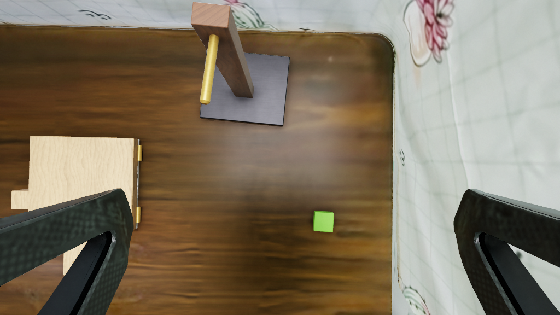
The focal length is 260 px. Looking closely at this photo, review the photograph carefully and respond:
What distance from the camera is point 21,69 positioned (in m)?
0.381

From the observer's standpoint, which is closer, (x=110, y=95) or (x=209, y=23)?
(x=209, y=23)

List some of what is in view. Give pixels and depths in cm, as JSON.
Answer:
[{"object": "stand", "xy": [232, 99], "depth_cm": 37.3}, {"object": "green square block", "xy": [322, 217], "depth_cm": 37.3}]

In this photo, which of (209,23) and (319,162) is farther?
(319,162)

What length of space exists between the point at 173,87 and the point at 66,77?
0.155 metres

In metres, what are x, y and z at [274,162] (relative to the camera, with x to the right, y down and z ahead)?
(-0.008, 0.008, 0.384)

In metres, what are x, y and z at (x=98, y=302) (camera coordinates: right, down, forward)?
(-0.043, 0.034, 0.062)

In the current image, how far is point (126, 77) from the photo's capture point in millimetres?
383

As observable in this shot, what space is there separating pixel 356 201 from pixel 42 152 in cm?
43.3

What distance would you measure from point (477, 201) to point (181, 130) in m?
0.374

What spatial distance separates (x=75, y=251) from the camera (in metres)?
0.348

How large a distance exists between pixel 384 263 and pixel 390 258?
12 millimetres

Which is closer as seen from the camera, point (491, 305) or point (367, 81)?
point (491, 305)

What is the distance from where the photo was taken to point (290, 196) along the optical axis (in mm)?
384

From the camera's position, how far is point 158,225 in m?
0.380

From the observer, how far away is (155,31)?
385 mm

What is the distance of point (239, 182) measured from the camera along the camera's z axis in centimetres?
38.3

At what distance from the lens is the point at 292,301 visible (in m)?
0.381
